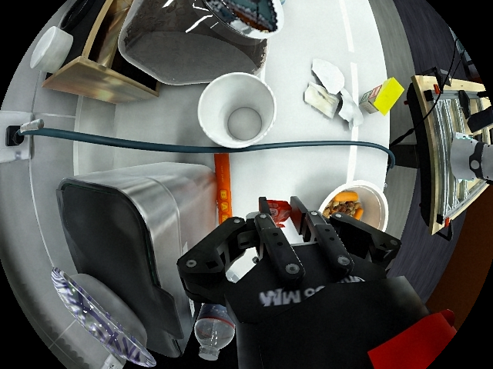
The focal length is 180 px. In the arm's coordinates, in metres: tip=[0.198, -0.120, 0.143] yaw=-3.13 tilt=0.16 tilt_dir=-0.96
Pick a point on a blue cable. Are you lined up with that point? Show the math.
Blue cable: pixel (258, 147)
Going straight down, the gripper lands at: (269, 182)
Error right in the picture ≈ -0.018 m
Error up in the picture ≈ 0.059 m
Picture right, in the arm's axes = (cos(yaw), sin(yaw)) = (cos(-3.13), sin(-3.13)) = (-1.000, -0.012)
Picture up, in the arm's axes = (-sin(yaw), cos(yaw)) = (0.012, -1.000)
Move = error right * picture right + error up * picture up = -0.018 * (-1.000, -0.012) + 0.059 * (0.012, -1.000) = (0.019, -0.059) m
New position = tip + move = (0.198, -0.120) + (0.019, -0.059) = (0.217, -0.179) m
Distance to move = sqrt(0.019^2 + (-0.059)^2) = 0.062 m
Lined up (within 0.02 m)? 0.062 >= 0.02, so no
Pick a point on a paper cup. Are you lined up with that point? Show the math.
Paper cup: pixel (246, 100)
Going straight down, the gripper lands at: (269, 182)
Error right in the picture ≈ -0.035 m
Error up in the picture ≈ 0.132 m
Picture right, in the arm's axes = (cos(yaw), sin(yaw)) = (cos(-3.13), sin(-3.13)) = (-1.000, -0.012)
Picture up, in the arm's axes = (-sin(yaw), cos(yaw)) = (0.012, -1.000)
Move = error right * picture right + error up * picture up = -0.035 * (-1.000, -0.012) + 0.132 * (0.012, -1.000) = (0.037, -0.132) m
New position = tip + move = (0.198, -0.120) + (0.037, -0.132) = (0.235, -0.252) m
Distance to move = sqrt(0.037^2 + (-0.132)^2) = 0.137 m
Lined up (within 0.02 m)? 0.137 >= 0.02, so no
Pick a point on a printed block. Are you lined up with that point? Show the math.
Printed block: pixel (369, 109)
Going straight down, the gripper lands at: (269, 182)
Error right in the picture ≈ 0.195 m
Error up in the picture ≈ 0.141 m
Picture right, in the arm's axes = (cos(yaw), sin(yaw)) = (cos(-3.13), sin(-3.13)) = (-1.000, -0.012)
Picture up, in the arm's axes = (-sin(yaw), cos(yaw)) = (0.012, -1.000)
Move = error right * picture right + error up * picture up = 0.195 * (-1.000, -0.012) + 0.141 * (0.012, -1.000) = (-0.193, -0.143) m
New position = tip + move = (0.198, -0.120) + (-0.193, -0.143) = (0.005, -0.263) m
Distance to move = sqrt((-0.193)^2 + (-0.143)^2) = 0.240 m
Lined up (within 0.02 m)? 0.240 >= 0.02, so no
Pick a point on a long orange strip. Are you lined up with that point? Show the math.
Long orange strip: pixel (225, 195)
Going straight down, the gripper lands at: (269, 182)
Error right in the picture ≈ -0.077 m
Error up in the picture ≈ -0.023 m
Picture right, in the arm's axes = (cos(yaw), sin(yaw)) = (cos(-3.13), sin(-3.13)) = (-1.000, -0.012)
Picture up, in the arm's axes = (-sin(yaw), cos(yaw)) = (0.012, -1.000)
Move = error right * picture right + error up * picture up = -0.077 * (-1.000, -0.012) + (-0.023) * (0.012, -1.000) = (0.077, 0.024) m
New position = tip + move = (0.198, -0.120) + (0.077, 0.024) = (0.275, -0.096) m
Distance to move = sqrt(0.077^2 + 0.024^2) = 0.081 m
Lined up (within 0.02 m)? 0.081 >= 0.02, so no
